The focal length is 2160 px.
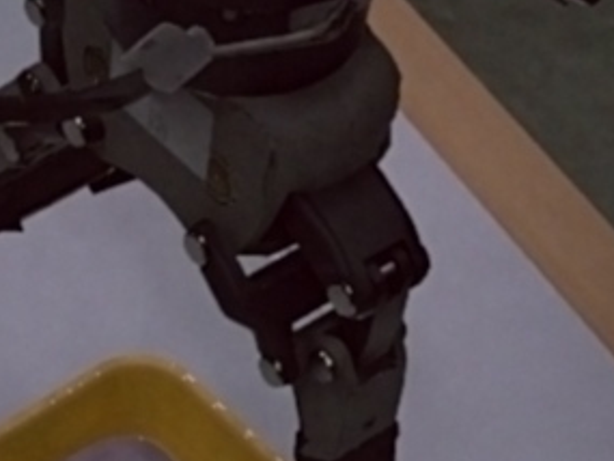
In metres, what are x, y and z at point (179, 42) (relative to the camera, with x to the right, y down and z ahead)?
(-0.023, -0.034, 0.397)

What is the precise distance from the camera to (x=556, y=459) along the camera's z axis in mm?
706

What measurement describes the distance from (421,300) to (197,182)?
29.0cm

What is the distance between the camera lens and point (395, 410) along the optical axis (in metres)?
0.496

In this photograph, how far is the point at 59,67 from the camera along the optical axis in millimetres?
519

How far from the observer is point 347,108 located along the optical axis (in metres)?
0.445

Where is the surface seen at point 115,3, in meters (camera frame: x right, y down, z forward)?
(-0.039, -0.046, 0.440)

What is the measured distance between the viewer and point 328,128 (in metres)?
0.442

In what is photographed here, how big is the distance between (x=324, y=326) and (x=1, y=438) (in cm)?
17.5

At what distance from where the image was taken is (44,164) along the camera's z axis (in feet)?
1.747

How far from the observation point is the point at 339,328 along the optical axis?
18.63 inches

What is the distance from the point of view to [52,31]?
0.513m

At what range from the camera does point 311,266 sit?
457 millimetres

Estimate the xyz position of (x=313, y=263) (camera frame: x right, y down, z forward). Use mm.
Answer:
(1, 7, 456)

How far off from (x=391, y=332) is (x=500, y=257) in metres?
0.296
